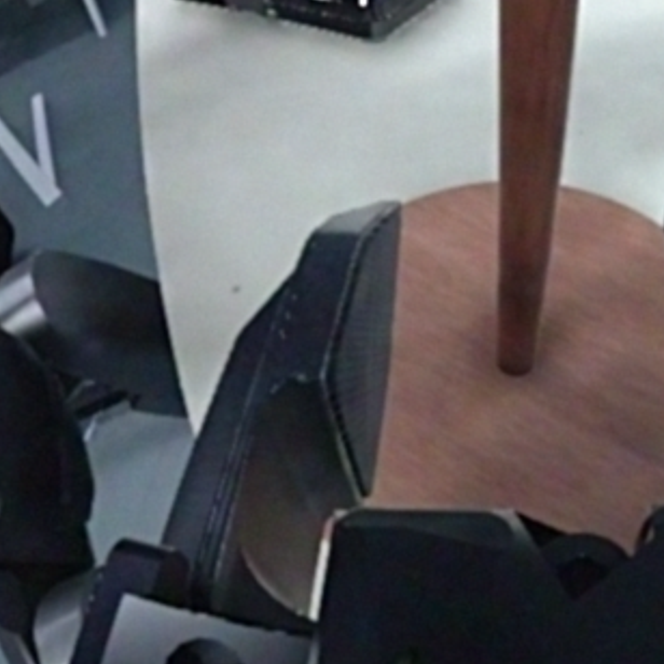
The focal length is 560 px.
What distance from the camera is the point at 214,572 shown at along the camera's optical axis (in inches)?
1.69

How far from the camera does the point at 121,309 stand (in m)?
0.393

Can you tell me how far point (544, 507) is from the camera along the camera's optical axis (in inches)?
5.08

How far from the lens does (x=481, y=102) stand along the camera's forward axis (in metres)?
0.228

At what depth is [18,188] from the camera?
1.659 metres

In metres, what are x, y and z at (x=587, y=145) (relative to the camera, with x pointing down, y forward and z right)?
(-0.075, 0.201, 0.102)

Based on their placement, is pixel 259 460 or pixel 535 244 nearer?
pixel 259 460

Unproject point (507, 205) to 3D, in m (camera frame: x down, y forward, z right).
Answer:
(-0.022, 0.094, 0.031)

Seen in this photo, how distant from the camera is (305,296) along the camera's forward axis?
0.214 ft

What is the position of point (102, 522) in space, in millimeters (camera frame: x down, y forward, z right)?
(379, 1016, -460)

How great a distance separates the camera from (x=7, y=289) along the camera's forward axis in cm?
35.4

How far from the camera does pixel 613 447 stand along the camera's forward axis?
0.131 meters

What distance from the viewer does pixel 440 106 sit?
231 mm

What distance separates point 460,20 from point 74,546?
361 mm

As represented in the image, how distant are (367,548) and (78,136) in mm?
2023

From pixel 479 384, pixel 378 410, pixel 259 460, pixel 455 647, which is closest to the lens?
pixel 455 647

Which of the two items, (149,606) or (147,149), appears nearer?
(149,606)

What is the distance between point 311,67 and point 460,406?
0.663 ft

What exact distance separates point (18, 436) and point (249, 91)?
0.213 metres

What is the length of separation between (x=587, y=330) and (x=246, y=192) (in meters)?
0.146

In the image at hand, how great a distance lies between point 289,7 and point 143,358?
0.258 m

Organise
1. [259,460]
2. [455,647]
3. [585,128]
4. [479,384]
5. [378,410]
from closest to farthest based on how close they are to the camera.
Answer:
[455,647] → [259,460] → [378,410] → [479,384] → [585,128]

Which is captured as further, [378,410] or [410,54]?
[410,54]
